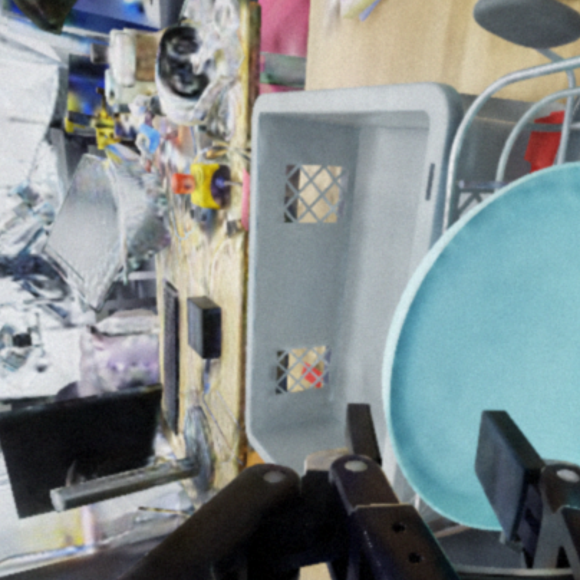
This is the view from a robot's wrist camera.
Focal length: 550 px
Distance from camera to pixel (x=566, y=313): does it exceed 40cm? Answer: No.
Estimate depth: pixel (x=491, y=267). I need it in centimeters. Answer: 26.5
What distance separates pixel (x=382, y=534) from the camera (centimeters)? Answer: 8.8
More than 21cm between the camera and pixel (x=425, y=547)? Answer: No.
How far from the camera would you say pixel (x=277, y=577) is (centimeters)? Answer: 11.4
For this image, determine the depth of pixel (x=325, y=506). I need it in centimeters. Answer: 11.3
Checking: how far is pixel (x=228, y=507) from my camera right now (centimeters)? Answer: 10.3
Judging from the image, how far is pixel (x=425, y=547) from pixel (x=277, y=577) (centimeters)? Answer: 4.4
